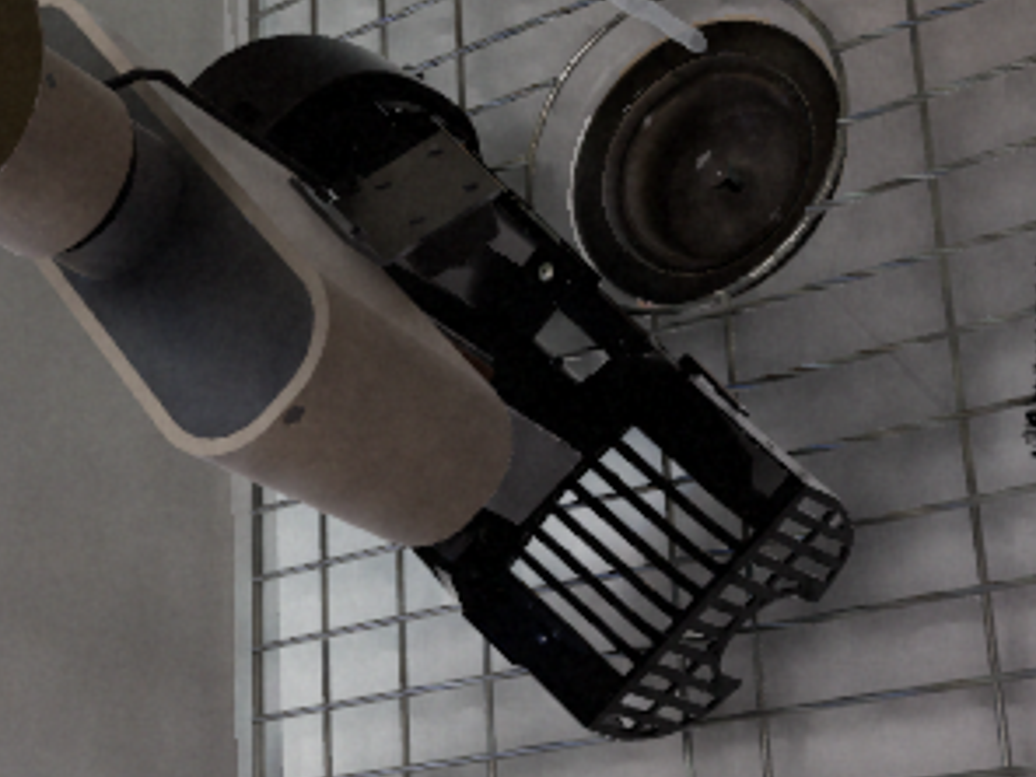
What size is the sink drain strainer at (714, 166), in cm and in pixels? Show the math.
Physical span ≈ 7.6 cm
Endpoints: (637, 244), (790, 91)
Apparent span = √((790 − 637)² + (244 − 91)²) = 216 px
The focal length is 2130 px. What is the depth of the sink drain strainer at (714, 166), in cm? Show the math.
Distance from the camera = focal length × physical span ÷ apparent span = 2130 × 7.6 ÷ 216 = 74.9 cm
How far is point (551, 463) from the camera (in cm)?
59.4
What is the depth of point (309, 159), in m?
0.71
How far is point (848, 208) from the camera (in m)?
0.72
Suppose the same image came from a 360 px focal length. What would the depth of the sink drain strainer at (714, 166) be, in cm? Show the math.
Distance from the camera = focal length × physical span ÷ apparent span = 360 × 7.6 ÷ 216 = 12.7 cm
